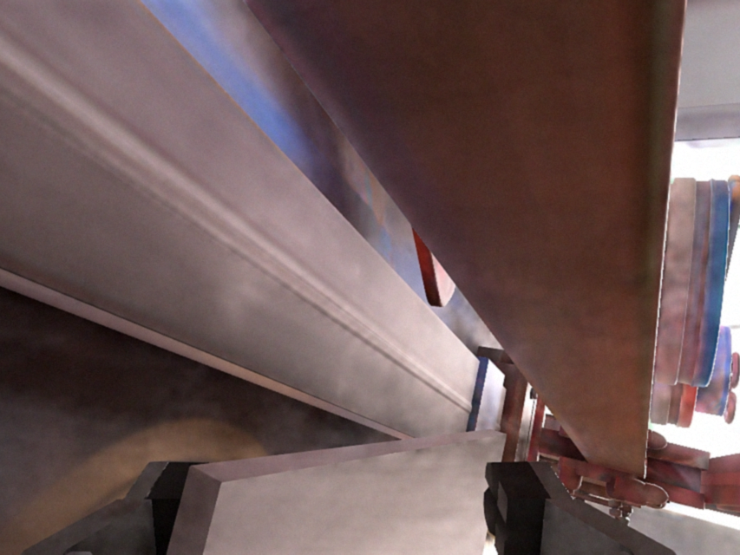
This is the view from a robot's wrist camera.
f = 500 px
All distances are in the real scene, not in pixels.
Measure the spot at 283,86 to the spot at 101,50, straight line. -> Straight line: 0.121 metres.
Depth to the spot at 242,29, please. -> 0.205 metres.
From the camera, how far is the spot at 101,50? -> The spot at 101,50 sits about 0.115 metres away.
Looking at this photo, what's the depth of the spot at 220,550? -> It's 0.099 metres away.
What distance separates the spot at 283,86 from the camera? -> 0.229 metres from the camera.
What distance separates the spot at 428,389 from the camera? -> About 0.309 metres from the camera.
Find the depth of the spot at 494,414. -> Somewhere near 0.423 metres.
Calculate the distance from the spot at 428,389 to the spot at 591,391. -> That's roughly 0.138 metres.
